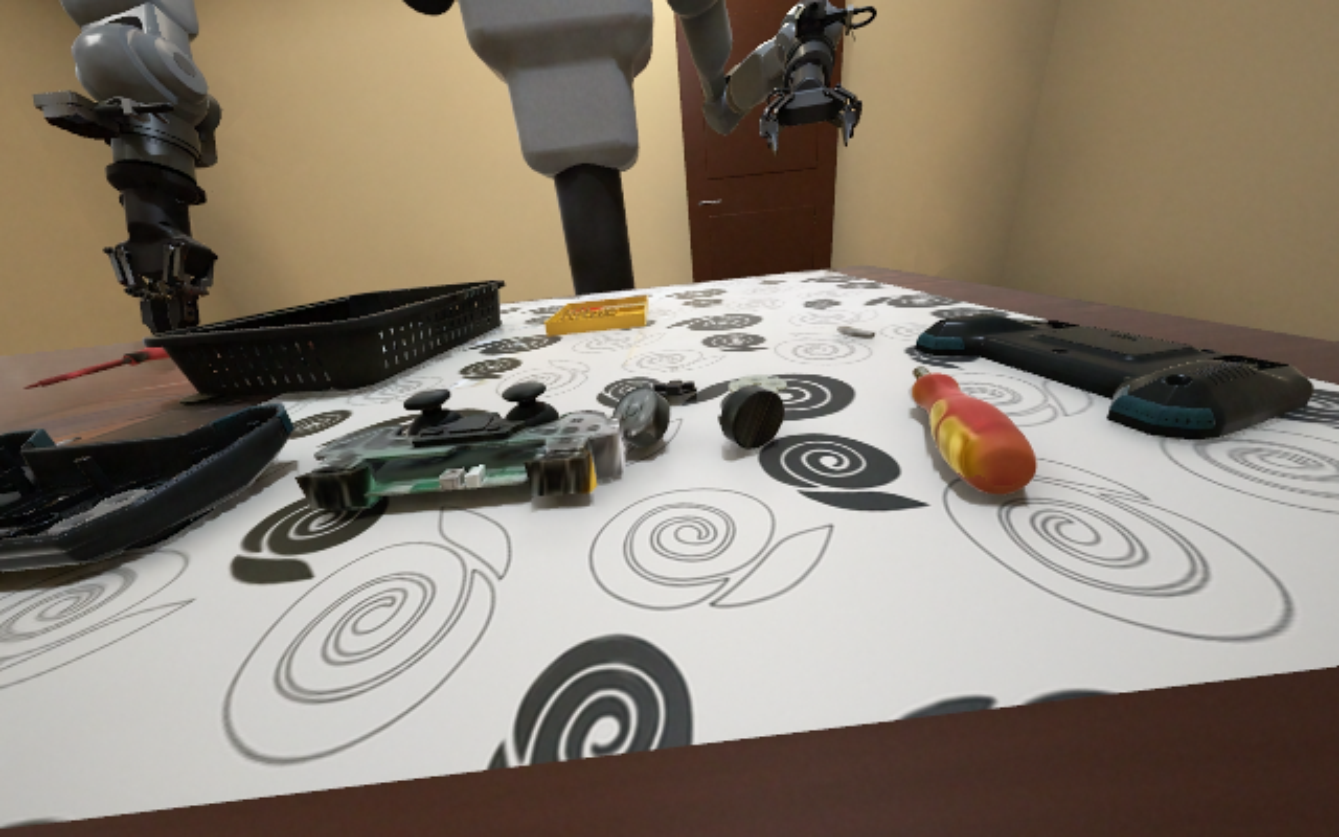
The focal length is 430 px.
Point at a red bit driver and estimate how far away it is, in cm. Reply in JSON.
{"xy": [957, 427], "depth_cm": 15.2}
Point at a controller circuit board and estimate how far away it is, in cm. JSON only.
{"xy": [580, 450], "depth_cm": 16.3}
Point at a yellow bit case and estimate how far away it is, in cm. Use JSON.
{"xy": [563, 325], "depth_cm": 44.7}
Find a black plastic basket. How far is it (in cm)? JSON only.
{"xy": [243, 365], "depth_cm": 33.1}
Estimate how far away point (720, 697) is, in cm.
9.2
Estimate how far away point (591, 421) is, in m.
0.184
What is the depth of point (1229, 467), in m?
0.147
